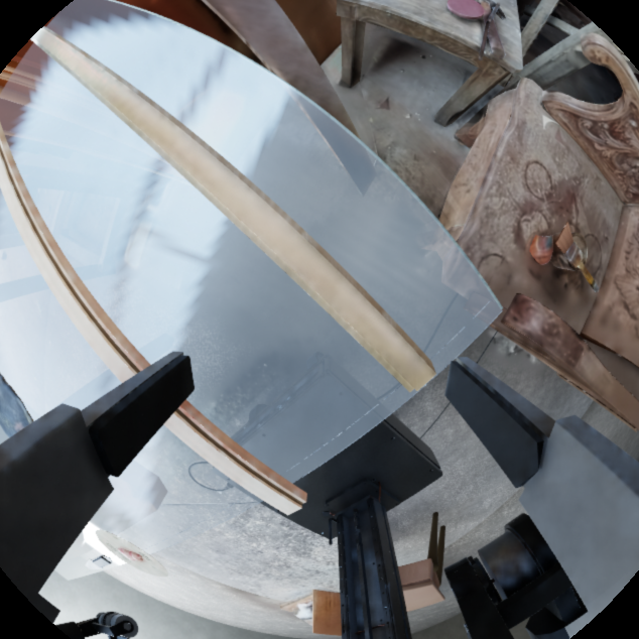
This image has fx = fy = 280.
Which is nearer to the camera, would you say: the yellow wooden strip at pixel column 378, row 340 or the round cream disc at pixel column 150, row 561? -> The yellow wooden strip.
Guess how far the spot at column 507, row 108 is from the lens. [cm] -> About 43.1 centimeters.
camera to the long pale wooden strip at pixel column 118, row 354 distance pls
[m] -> About 0.106 meters.
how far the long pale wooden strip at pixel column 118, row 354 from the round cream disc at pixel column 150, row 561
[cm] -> About 26.5 centimeters.
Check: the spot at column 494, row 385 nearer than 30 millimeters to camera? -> No.
